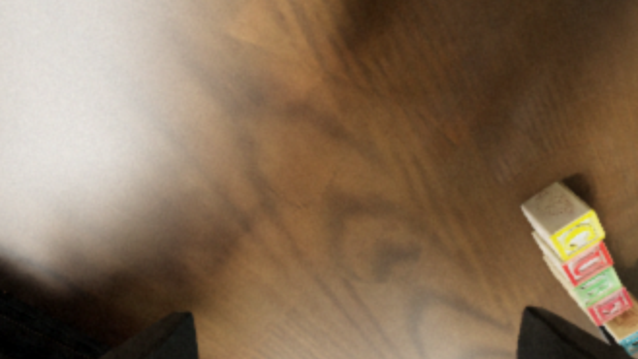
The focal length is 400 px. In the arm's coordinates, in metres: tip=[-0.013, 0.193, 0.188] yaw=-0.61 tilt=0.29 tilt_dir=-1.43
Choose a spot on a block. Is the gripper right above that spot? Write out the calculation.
Block: at (553, 208)
Where the gripper would land: (295, 101)
Offset right in the picture ≈ 0.152 m
Offset up in the picture ≈ -0.083 m
Picture right, in the arm's axes = (cos(yaw), sin(yaw)) = (cos(-0.61), sin(-0.61)) = (0.820, -0.573)
Picture up, in the arm's axes = (-sin(yaw), cos(yaw)) = (0.573, 0.820)
Move = offset right · picture right + offset up · picture up = 0.152 · (0.820, -0.573) + (-0.083) · (0.573, 0.820) = (0.077, -0.155) m
Goal = tip + move = (-0.013, 0.193) + (0.077, -0.155) = (0.064, 0.038) m
Distance to move = √(0.077² + (-0.155)²) = 0.173 m
Lined up (within 0.02 m)? 0.173 ≥ 0.02, so no
